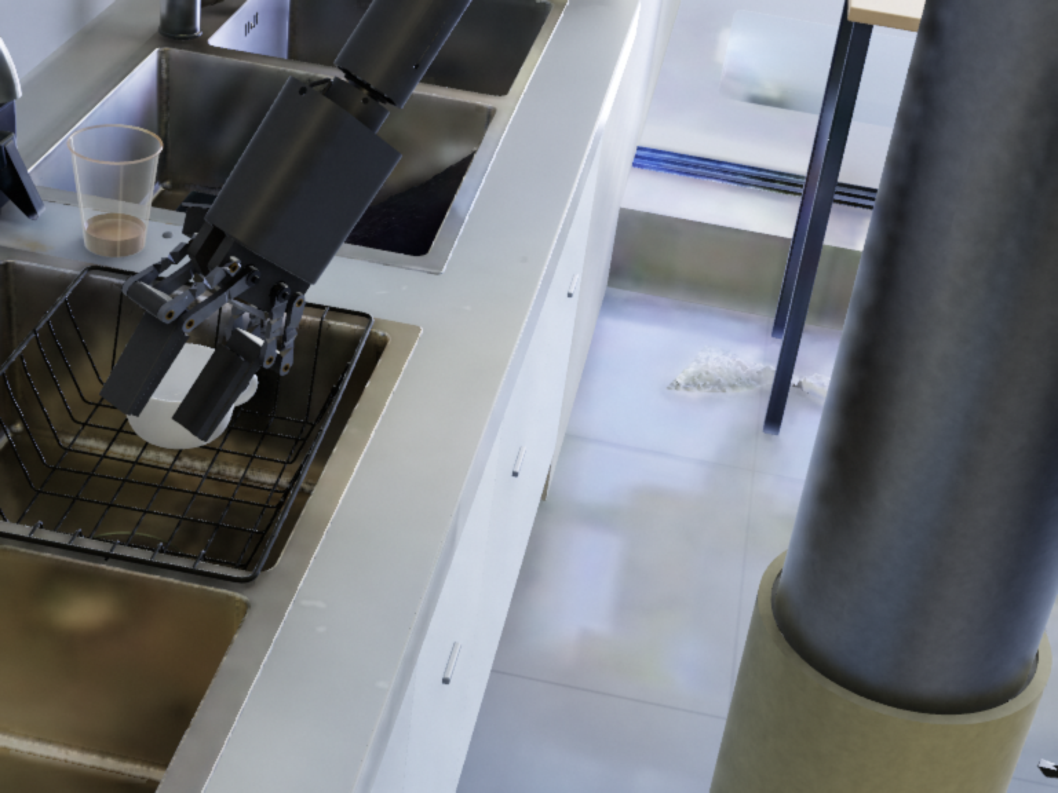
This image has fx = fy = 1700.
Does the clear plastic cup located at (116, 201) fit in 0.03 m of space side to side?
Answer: No.
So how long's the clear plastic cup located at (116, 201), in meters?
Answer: Around 0.1 m long.
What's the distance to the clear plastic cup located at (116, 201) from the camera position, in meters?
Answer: I'd say 1.4 m.
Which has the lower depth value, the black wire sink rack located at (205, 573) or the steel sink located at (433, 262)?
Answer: The black wire sink rack, it seems.
